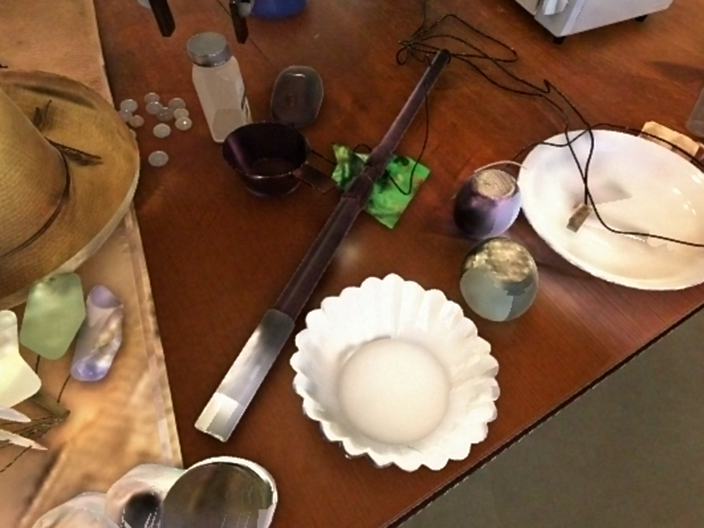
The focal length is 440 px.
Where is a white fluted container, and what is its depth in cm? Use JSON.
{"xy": [371, 382], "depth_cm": 37.6}
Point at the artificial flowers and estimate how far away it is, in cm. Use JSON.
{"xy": [8, 374], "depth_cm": 33.8}
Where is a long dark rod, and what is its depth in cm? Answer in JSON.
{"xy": [309, 273], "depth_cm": 40.5}
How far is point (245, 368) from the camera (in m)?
0.354
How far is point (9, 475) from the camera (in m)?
0.328
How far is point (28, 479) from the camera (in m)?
0.327
